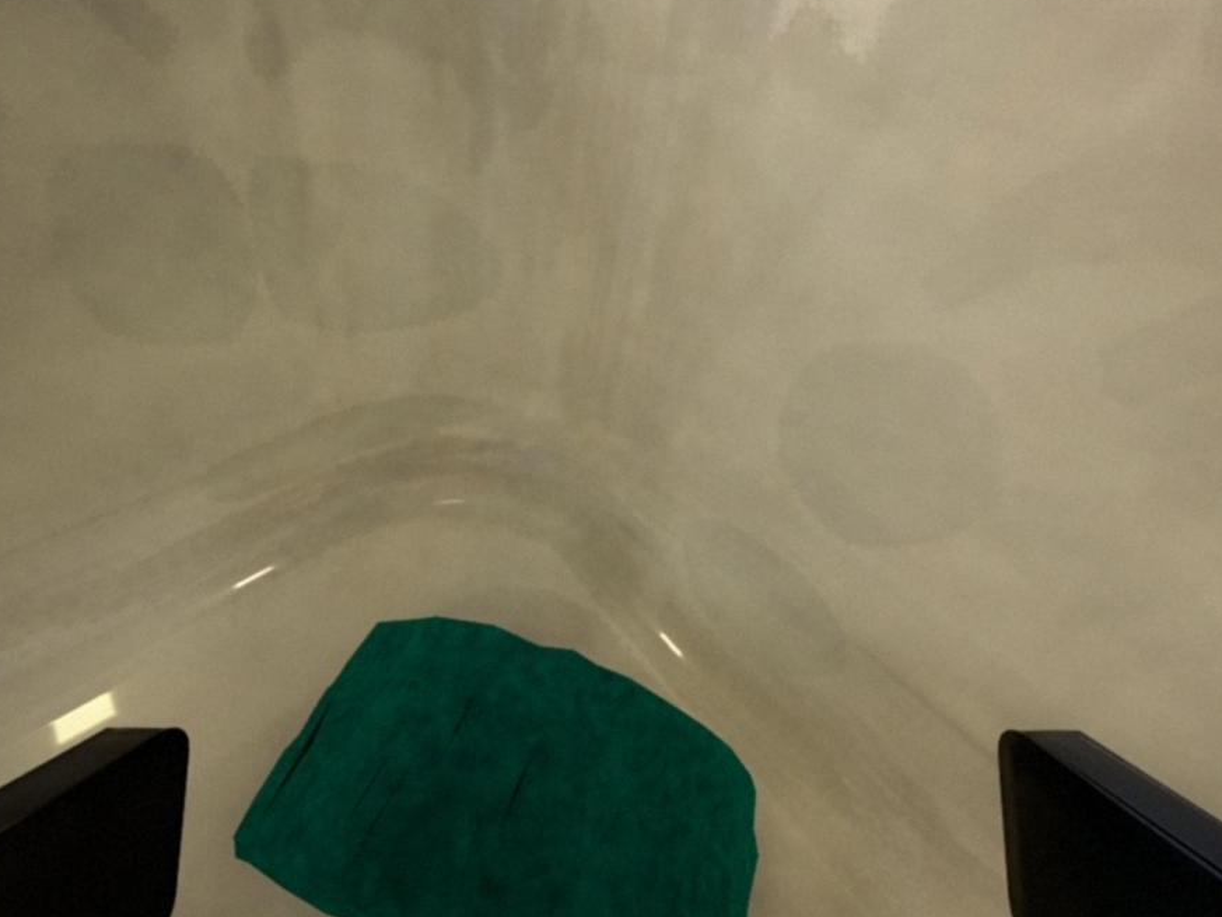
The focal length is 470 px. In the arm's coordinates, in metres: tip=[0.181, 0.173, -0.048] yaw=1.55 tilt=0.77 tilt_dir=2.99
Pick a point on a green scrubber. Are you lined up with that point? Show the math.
Green scrubber: pixel (438, 760)
Where the gripper would land if it went straight down: (582, 766)
Gap right in the image ~ -0.021 m
Gap up in the image ~ 0.000 m
Image right, in the arm's axes = (cos(yaw), sin(yaw)) = (cos(1.55), sin(1.55)) = (0.021, 1.000)
Image up, in the arm's axes = (-sin(yaw), cos(yaw)) = (-1.000, 0.021)
Move = gap right * image right + gap up * image up = -0.021 * (0.021, 1.000) + 0.000 * (-1.000, 0.021) = (0.000, -0.021) m
Goal = tip + move = (0.181, 0.173) + (0.000, -0.021) = (0.181, 0.152) m
Length of the move = sqrt(0.000**2 + (-0.021)**2) = 0.021 m
Lined up (within 0.02 m)? 0.021 >= 0.02, so no
